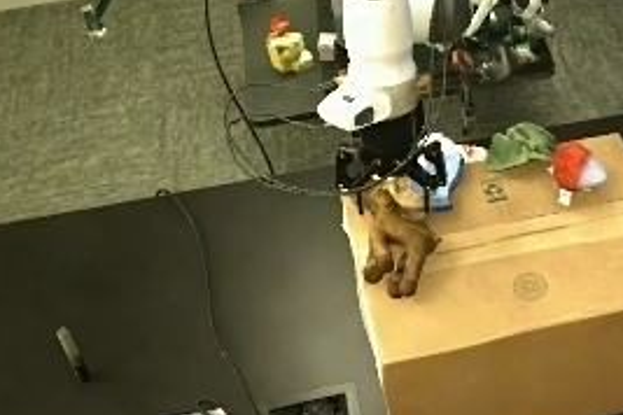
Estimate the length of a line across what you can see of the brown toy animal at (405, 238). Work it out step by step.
True size ≈ 10.4 cm
Edge pixels: (369, 237), (440, 239)
Size in the image = √((440 − 369)² + (239 − 237)²) = 71 px
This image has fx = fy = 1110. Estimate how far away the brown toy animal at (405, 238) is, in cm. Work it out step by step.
Distance = focal length × true size / size in the image = 1110 × 10.4 / 71 = 162.6 cm
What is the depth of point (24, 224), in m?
2.125
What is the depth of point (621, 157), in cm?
175.3
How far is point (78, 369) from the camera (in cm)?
180.8
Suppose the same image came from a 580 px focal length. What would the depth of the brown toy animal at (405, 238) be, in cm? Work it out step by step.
Distance = focal length × true size / size in the image = 580 × 10.4 / 71 = 85.0 cm
